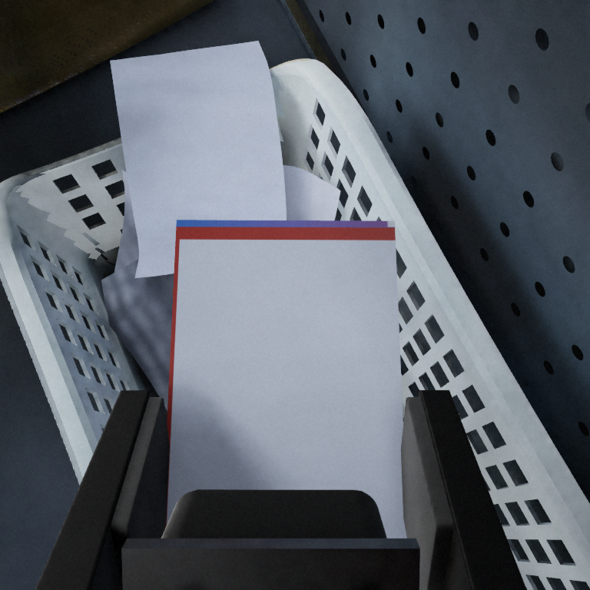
Of the white paper at pixel x=203, y=129 and the white plastic basket at pixel x=570, y=521, the one nearer the lens is the white plastic basket.
In this photo, of the point at x=44, y=126 and the point at x=157, y=370, the one closer to the camera is the point at x=157, y=370.
The distance between the lens and the point at x=303, y=376 is 15.7 cm.
The point at x=429, y=365 appears at a camera distance of 22.4 cm.
From the camera's viewpoint, the farther of the point at x=440, y=462 and the point at x=107, y=63 is the point at x=107, y=63.
The distance between the camera and the point at x=130, y=306 comes out to 26.3 cm.
